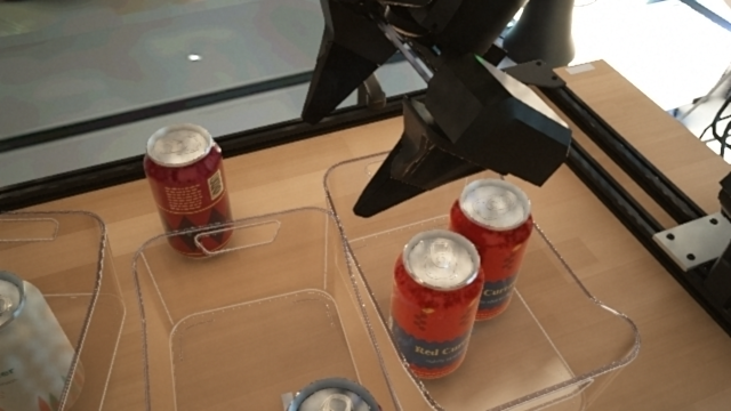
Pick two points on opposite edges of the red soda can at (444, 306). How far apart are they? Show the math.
True span ~ 6.4 cm
Edge pixels: (392, 293), (476, 314)
Apparent span = sqrt((476 - 392)**2 + (314 - 293)**2) = 87 px
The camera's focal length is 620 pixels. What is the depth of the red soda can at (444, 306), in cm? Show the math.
Distance = focal length * true span / apparent span = 620 * 6.4 / 87 = 45.6 cm
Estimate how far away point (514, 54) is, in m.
2.201
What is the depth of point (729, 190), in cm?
49.8
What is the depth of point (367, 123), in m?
0.746
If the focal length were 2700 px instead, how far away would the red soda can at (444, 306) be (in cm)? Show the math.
Distance = focal length * true span / apparent span = 2700 * 6.4 / 87 = 198.6 cm
